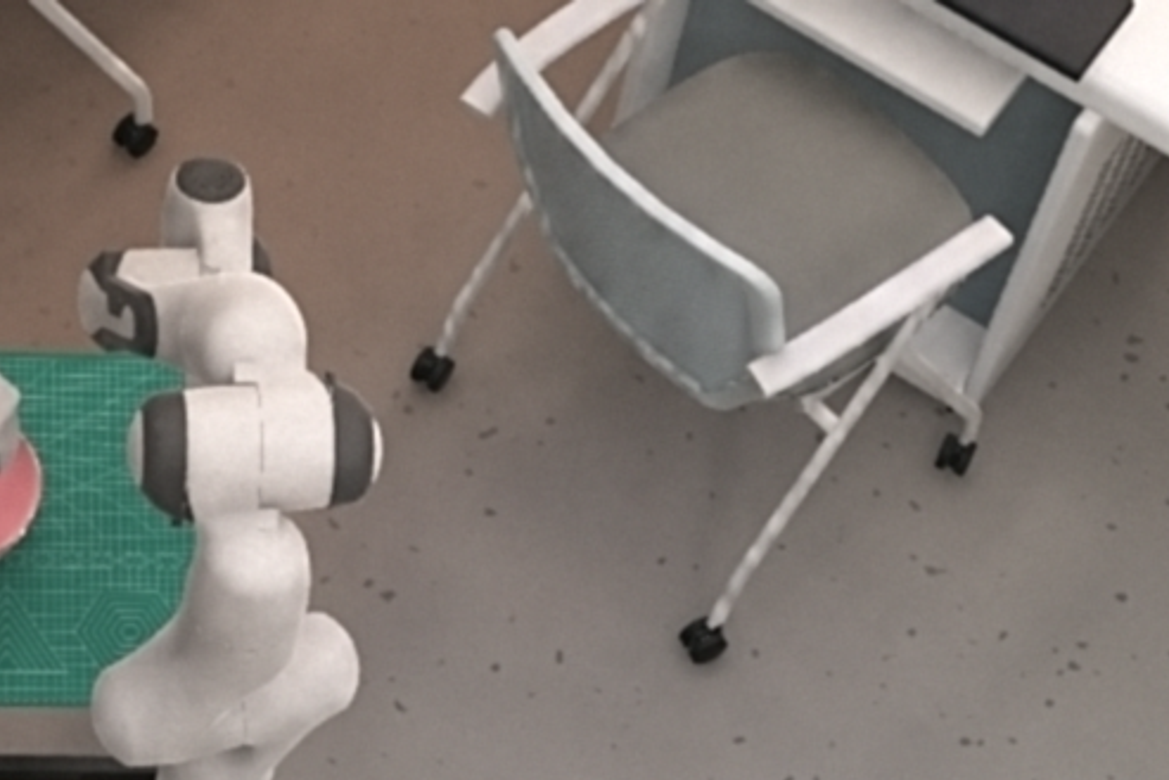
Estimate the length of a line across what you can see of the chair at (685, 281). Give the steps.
Physical size ~ 64.8 cm
Endpoints: (481, 75), (843, 440)
Size in pixels = sqrt((843 - 481)**2 + (440 - 75)**2) = 514 px
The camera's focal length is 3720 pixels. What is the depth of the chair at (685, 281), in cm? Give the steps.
Depth = focal length * physical size / size in pixels = 3720 * 64.8 / 514 = 469.0 cm
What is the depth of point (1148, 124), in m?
4.553
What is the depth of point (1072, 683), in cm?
498.9
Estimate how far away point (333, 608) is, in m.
4.905
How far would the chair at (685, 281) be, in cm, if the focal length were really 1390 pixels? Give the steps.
Depth = focal length * physical size / size in pixels = 1390 * 64.8 / 514 = 175.2 cm
